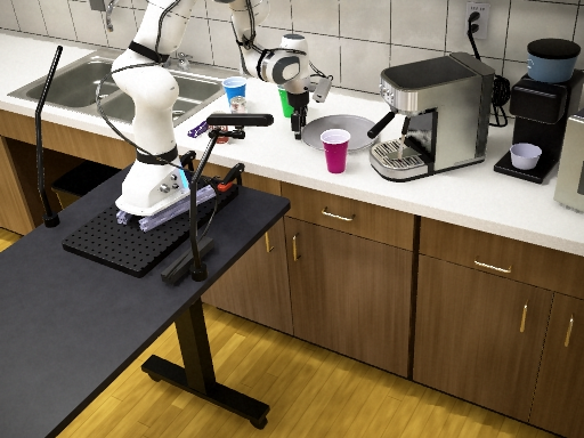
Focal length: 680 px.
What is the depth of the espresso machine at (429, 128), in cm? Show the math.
Real size ≈ 36.1 cm
Opposite edges: (425, 177), (437, 57)
Size in the image = √((437 − 425)² + (177 − 57)²) = 121 px
Depth = focal length × real size ÷ size in the image = 680 × 36.1 ÷ 121 = 202.9 cm
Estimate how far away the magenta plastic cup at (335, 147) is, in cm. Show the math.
Real size ≈ 14.0 cm
Opposite edges: (335, 129), (335, 174)
Size in the image = 174 − 129 = 45 px
Depth = focal length × real size ÷ size in the image = 680 × 14.0 ÷ 45 = 211.6 cm
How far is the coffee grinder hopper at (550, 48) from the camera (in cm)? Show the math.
Real size ≈ 14.4 cm
Opposite edges: (526, 48), (580, 48)
Size in the image = 580 − 526 = 54 px
Depth = focal length × real size ÷ size in the image = 680 × 14.4 ÷ 54 = 181.3 cm
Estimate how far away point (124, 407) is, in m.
2.516
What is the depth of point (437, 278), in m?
2.096
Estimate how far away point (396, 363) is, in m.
2.395
